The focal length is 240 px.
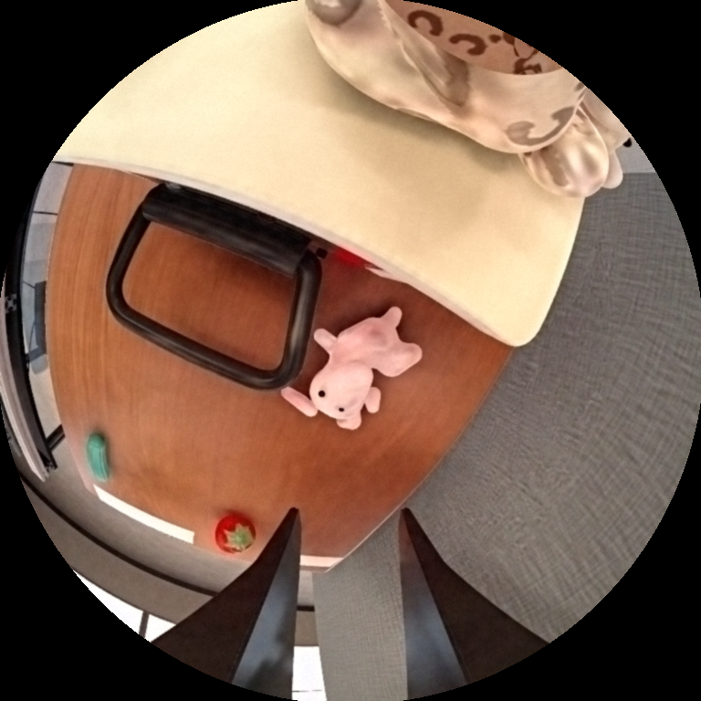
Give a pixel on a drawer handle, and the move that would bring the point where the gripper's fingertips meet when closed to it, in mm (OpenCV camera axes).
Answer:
(212, 220), offset (-44, -103, -10)

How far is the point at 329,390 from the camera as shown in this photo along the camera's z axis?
118 mm

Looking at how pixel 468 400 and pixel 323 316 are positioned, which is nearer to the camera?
pixel 323 316

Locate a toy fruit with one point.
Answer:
(239, 536)

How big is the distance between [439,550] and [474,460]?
87 millimetres

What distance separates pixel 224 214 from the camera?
6.4 cm

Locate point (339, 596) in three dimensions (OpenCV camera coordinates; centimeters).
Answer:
(-1.6, 34.9, 22.0)

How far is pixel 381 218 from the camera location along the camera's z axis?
1.09 inches

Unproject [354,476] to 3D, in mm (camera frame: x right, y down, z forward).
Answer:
(3, 102, 181)

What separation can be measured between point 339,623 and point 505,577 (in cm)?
27.3

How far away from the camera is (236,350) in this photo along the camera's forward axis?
5.19 inches

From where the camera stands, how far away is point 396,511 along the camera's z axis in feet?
0.737

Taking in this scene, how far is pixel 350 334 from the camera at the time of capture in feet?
0.400

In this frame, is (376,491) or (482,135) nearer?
(482,135)

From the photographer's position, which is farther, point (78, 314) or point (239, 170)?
point (78, 314)

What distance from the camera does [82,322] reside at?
10.3 cm

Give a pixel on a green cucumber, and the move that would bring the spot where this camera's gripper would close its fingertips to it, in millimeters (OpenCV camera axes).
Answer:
[94, 448], offset (-234, 29, 48)

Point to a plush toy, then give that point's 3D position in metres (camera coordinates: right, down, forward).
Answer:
(336, 392), at (-0.007, 0.020, 0.115)

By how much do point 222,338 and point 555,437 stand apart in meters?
0.217

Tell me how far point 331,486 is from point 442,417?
10.7cm

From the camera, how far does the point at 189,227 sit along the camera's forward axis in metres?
0.063
